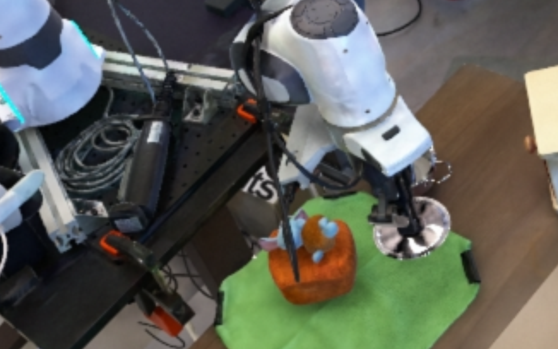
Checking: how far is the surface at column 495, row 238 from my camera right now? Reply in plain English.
Roughly 1.43 m.
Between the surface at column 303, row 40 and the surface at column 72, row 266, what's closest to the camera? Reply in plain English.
the surface at column 303, row 40
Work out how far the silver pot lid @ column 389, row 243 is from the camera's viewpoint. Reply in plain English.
Maybe 1.41 m.
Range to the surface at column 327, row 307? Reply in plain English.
Somewhere near 1.44 m.
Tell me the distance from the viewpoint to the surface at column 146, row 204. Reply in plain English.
Its depth is about 1.50 m.
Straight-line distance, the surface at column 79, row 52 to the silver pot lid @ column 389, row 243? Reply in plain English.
I get 0.56 m.
